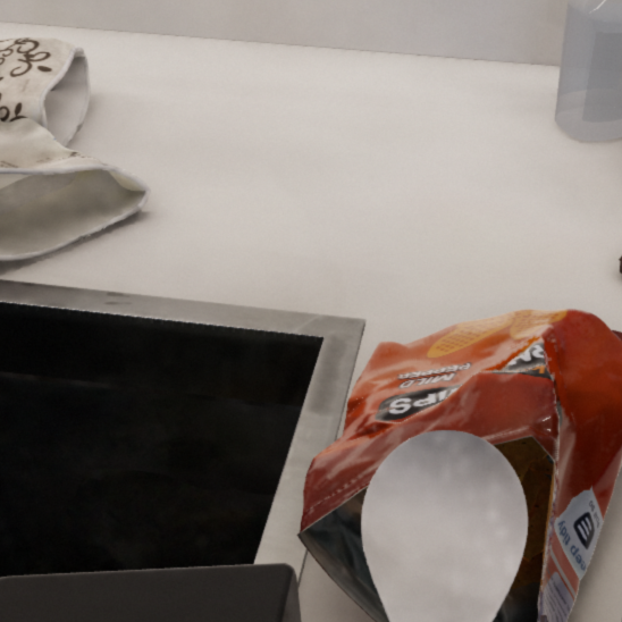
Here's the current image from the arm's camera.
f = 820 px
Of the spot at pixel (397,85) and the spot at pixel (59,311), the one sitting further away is the spot at pixel (397,85).
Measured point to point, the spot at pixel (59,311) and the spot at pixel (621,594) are 11 inches apart.
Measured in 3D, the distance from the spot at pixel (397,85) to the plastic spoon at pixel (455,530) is 19 inches.
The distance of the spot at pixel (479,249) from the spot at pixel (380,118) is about 7 inches.
